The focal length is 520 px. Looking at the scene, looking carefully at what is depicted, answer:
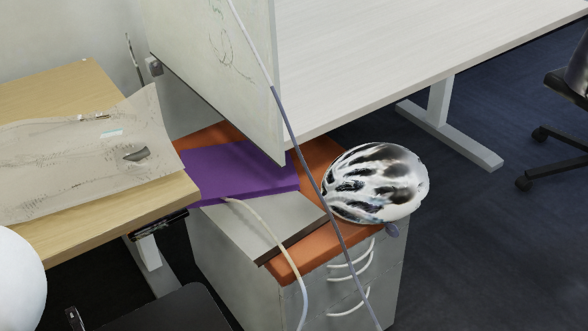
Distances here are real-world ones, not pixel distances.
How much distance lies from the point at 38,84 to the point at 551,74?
5.535 ft

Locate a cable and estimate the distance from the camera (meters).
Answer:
[279,243], 1.098 meters

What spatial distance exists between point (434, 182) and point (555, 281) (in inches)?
22.89

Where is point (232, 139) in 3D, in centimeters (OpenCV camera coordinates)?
(-17.3, -7.2, 145.0)

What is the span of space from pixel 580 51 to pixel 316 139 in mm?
959

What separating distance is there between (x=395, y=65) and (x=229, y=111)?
0.465 meters

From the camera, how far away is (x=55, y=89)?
1.402 meters

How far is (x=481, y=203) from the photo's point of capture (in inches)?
79.19

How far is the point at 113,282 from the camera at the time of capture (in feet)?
5.840

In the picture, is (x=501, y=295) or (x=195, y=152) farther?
(x=501, y=295)

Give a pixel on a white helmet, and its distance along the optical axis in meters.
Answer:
(398,187), 1.150 meters

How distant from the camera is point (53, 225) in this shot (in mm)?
1006

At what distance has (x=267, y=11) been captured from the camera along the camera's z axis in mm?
931

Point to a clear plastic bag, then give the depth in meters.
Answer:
(27, 188), 1.060 meters

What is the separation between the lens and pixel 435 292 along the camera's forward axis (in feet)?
5.586

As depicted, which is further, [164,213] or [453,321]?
[453,321]

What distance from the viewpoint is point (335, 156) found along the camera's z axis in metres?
1.376

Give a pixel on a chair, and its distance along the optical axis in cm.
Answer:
(553, 77), 185.2 cm

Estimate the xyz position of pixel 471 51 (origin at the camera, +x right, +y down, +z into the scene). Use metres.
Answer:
(0.488, -0.312, 1.430)

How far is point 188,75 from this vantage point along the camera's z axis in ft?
4.640

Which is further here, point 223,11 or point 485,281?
point 485,281
